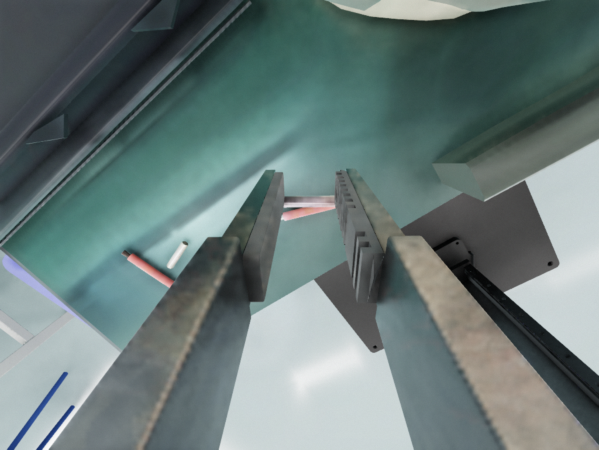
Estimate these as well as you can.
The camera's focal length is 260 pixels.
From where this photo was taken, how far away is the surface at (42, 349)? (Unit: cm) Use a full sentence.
Measured from the camera, the surface at (42, 349) is 122.2 cm away.
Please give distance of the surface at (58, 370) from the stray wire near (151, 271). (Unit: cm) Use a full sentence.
The direct distance between the surface at (58, 370) and the stray wire near (151, 271) works out to 167.3 cm.
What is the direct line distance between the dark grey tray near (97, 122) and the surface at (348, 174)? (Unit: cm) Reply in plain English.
Straight-line distance, the dark grey tray near (97, 122) to the surface at (348, 174): 10.6 cm.
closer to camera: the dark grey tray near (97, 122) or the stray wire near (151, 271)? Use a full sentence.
Of the dark grey tray near (97, 122) and the stray wire near (151, 271), nearest the camera position is the dark grey tray.
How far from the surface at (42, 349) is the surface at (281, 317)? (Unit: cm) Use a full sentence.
distance from the surface at (281, 317) to the surface at (42, 349) is roughly 114.2 cm
